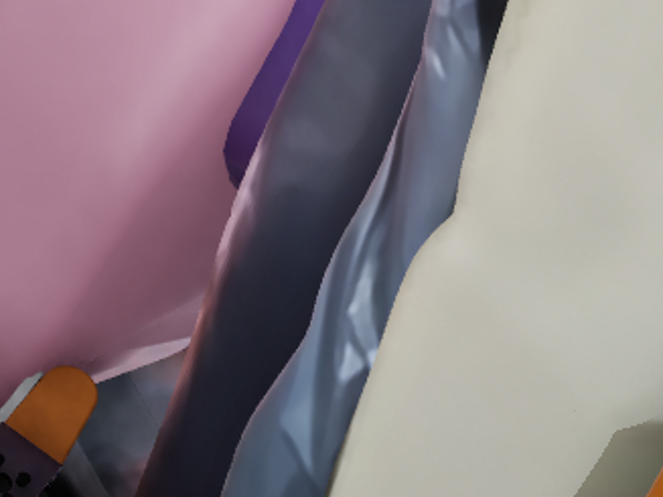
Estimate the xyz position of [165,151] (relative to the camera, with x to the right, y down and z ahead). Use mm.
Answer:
(-43, -25, 1279)

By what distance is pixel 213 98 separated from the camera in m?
1.274

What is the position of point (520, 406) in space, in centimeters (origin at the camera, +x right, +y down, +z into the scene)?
(4.4, 3.7, 115.2)

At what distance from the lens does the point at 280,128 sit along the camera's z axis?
4.095 feet

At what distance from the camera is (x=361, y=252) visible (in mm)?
1171

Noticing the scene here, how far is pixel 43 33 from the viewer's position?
128.5 centimetres

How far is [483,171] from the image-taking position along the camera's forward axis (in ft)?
3.683

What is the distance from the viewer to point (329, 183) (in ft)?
4.082

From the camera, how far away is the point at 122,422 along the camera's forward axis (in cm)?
140.7

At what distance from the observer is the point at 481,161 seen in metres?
1.121

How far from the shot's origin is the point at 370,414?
1.167 meters

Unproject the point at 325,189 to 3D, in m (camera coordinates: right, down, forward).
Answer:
(-0.002, -0.015, 1.246)
